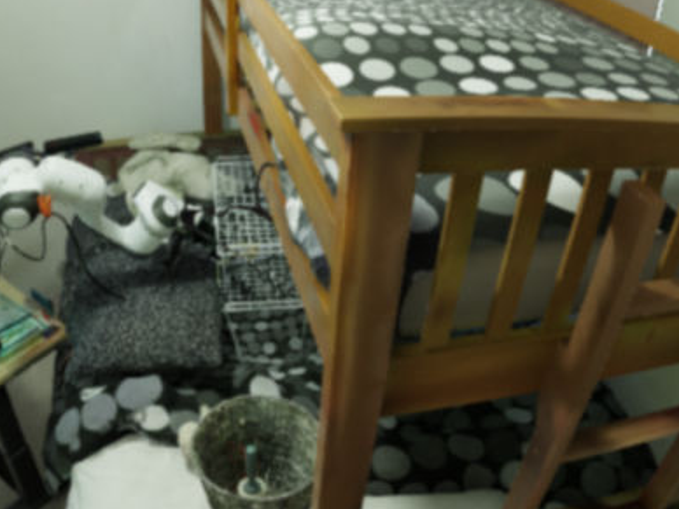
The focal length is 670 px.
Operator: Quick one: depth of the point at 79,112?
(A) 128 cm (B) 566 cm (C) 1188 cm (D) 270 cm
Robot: D
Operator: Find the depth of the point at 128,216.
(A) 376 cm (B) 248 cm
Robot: B
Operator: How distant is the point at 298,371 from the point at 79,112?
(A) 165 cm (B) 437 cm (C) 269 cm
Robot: A
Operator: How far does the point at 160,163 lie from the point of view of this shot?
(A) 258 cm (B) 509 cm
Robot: A
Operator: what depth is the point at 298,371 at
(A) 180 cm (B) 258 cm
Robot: A
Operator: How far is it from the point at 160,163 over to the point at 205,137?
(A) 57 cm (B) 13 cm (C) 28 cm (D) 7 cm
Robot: C
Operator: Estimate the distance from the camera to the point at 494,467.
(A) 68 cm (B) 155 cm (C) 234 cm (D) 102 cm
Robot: B
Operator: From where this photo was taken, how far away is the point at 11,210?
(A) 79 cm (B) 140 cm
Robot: B
